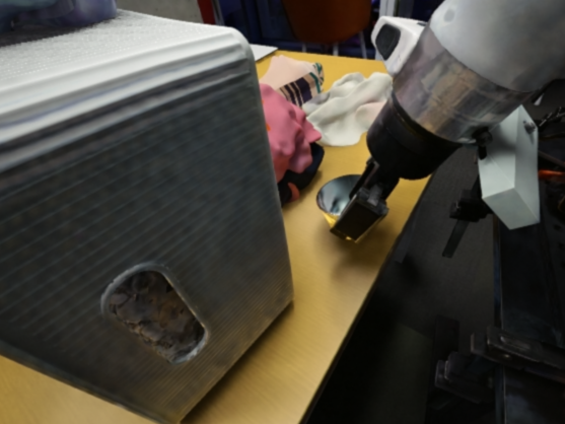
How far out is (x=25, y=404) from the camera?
30.4 cm

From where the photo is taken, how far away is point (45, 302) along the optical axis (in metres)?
0.12

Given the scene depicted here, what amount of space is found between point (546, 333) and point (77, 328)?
0.35m

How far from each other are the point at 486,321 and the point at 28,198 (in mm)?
1230

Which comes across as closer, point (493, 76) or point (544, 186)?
point (493, 76)

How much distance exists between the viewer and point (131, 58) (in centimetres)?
12.1

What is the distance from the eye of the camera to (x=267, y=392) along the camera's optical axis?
0.28 metres

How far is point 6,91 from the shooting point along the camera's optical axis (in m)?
0.10

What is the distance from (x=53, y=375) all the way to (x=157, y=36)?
0.17 meters

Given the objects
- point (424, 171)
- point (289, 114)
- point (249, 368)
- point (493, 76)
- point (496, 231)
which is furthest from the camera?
point (289, 114)

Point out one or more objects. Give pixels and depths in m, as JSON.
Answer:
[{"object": "white basket", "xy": [86, 112], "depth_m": 0.109}]

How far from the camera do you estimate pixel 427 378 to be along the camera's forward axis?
34.31 inches

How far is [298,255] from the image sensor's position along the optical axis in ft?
1.24

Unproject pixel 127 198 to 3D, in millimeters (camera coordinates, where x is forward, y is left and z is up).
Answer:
(133, 70, 6)

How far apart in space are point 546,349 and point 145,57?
0.30 m

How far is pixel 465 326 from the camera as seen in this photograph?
95.8 cm

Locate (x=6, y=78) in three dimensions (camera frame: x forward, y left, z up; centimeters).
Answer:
(10.5, 9.7, 4.7)

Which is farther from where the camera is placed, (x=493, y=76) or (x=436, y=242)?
(x=436, y=242)
